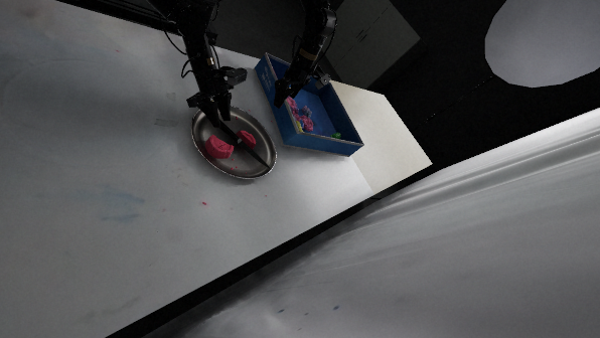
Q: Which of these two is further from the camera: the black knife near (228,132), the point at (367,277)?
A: The black knife near (228,132)
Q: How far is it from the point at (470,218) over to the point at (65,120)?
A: Around 75.4 centimeters
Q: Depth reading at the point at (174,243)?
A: Around 42.3 centimeters
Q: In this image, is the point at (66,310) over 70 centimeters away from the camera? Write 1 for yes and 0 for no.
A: 0
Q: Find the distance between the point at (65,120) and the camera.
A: Around 41.3 centimeters
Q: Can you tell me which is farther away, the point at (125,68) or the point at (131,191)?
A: The point at (125,68)
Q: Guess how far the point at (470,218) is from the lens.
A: Around 38.2 centimeters
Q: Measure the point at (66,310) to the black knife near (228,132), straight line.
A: Around 46.2 centimeters
